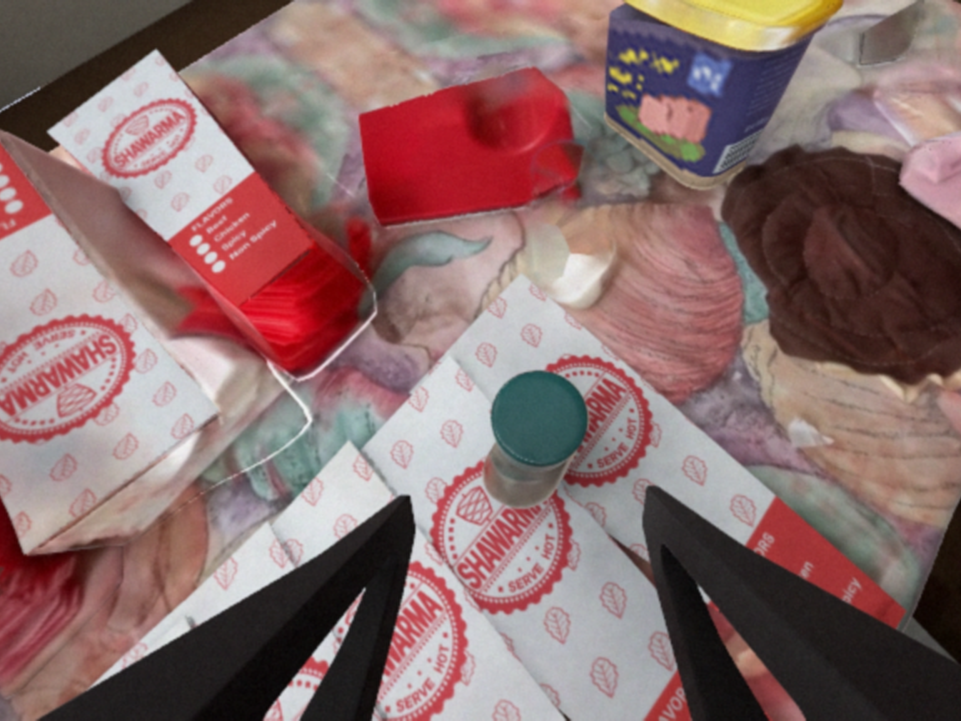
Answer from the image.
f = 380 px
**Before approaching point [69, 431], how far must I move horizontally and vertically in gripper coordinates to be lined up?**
The in-plane displacement from the gripper axis to point [69, 431] amounts to 24.0 cm left and 3.1 cm down.

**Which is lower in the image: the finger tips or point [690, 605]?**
In the image, point [690, 605] appears lower than the finger tips.

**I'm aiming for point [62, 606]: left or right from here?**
Hmm, left.

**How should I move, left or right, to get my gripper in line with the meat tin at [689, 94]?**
Right!

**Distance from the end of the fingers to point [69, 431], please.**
About 25.4 cm.

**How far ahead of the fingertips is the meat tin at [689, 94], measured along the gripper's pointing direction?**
That'd be 19.9 cm.

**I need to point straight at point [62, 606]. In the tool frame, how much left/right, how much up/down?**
The gripper should go 24.9 cm left and 12.1 cm down.

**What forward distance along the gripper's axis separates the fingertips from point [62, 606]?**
4.5 cm from the fingertips.

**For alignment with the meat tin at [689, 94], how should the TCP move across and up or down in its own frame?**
Move 9.8 cm right and 14.2 cm up.

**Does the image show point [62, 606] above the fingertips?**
No.

